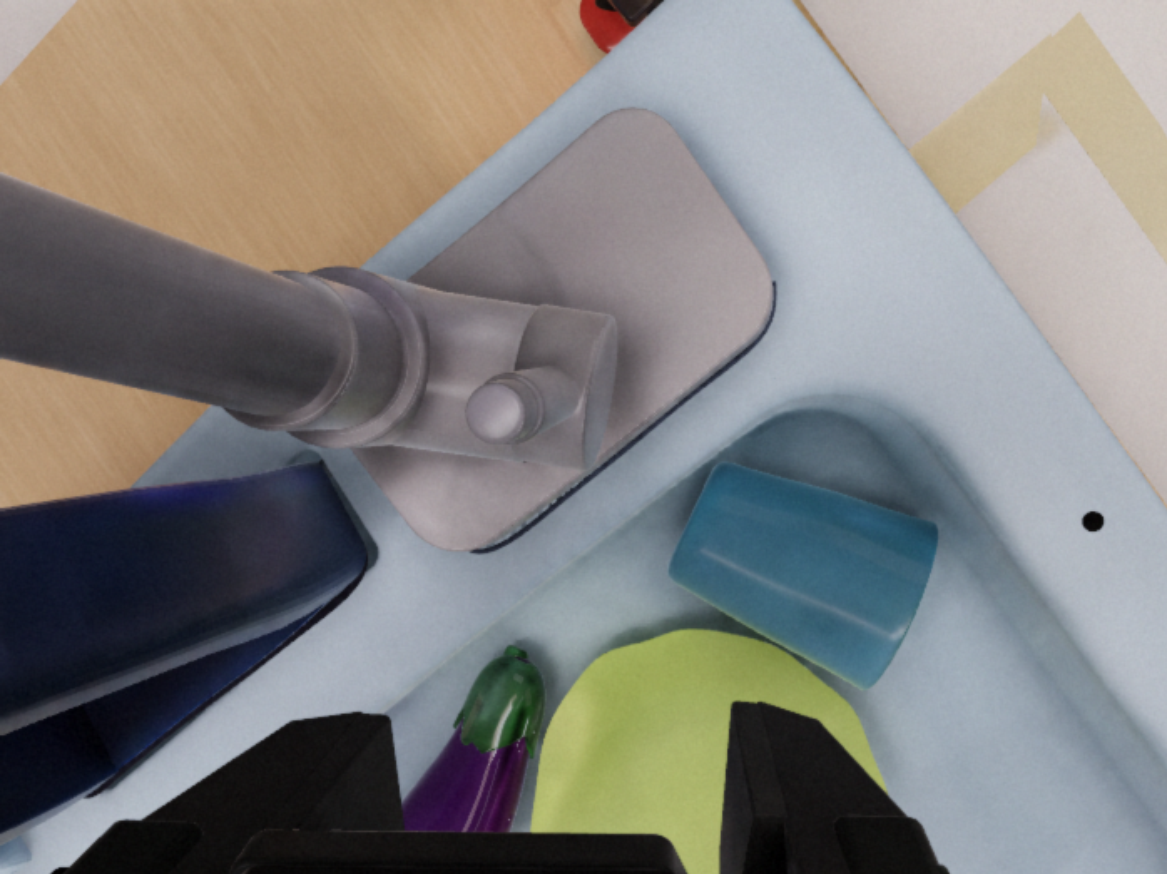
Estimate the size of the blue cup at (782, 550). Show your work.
Actual size ≈ 4.8 cm
Edge pixels: (694, 509), (915, 614)
Apparent size = √((915 - 694)² + (614 - 509)²) = 245 px
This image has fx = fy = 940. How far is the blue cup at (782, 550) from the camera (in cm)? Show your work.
Depth = focal length × actual size / apparent size = 940 × 4.8 / 245 = 18.4 cm
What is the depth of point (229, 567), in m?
0.134
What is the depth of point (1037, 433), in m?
0.163
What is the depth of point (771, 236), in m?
0.165
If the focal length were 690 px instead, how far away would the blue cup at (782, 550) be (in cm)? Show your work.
Depth = focal length × actual size / apparent size = 690 × 4.8 / 245 = 13.5 cm
